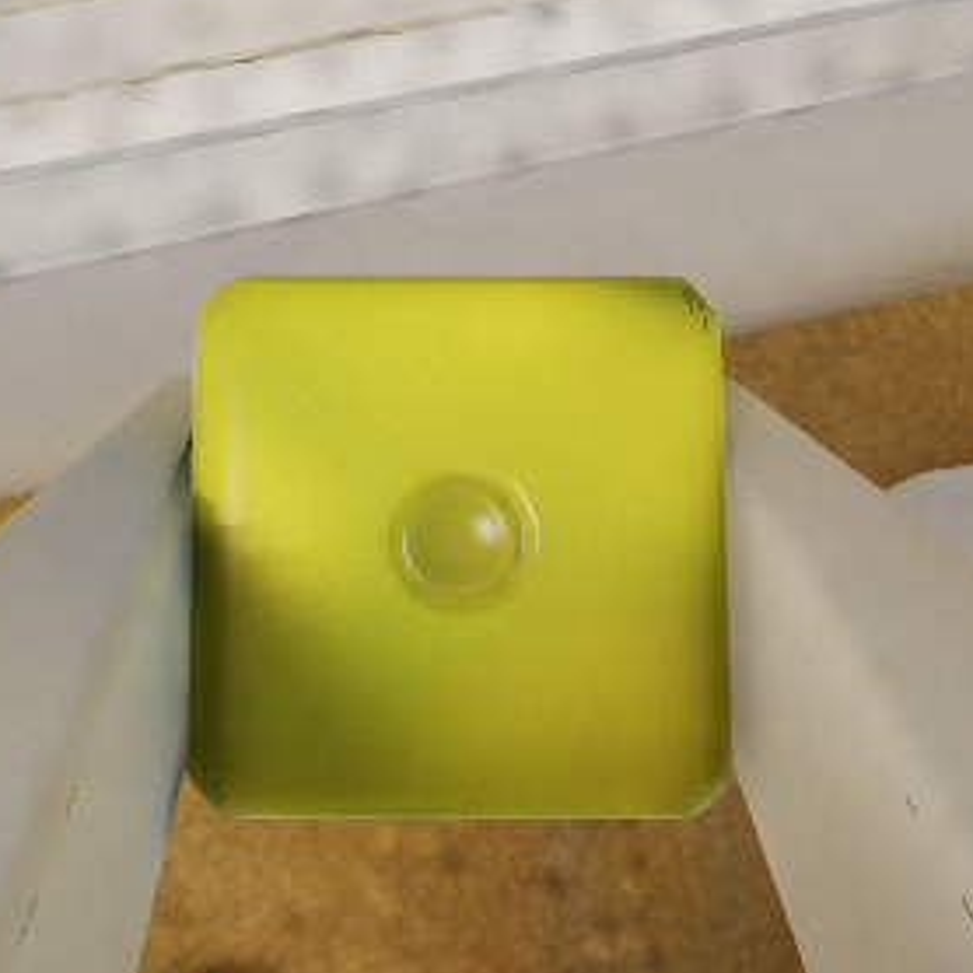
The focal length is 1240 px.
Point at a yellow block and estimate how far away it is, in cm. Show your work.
Position in the image: (540, 442)
Opposite edges: (460, 277), (460, 818)
Apparent span = 818 - 277 = 541 px
True span ~ 3.4 cm
Depth = focal length * true span / apparent span = 1240 * 3.4 / 541 = 7.8 cm
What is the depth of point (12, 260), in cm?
18.3
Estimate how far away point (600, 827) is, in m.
0.39
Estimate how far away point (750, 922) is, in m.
0.38
